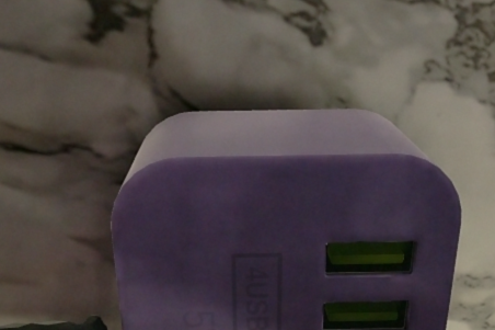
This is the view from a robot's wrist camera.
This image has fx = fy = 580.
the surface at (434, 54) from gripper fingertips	2.7 inches
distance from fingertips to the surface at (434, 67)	2.6 inches
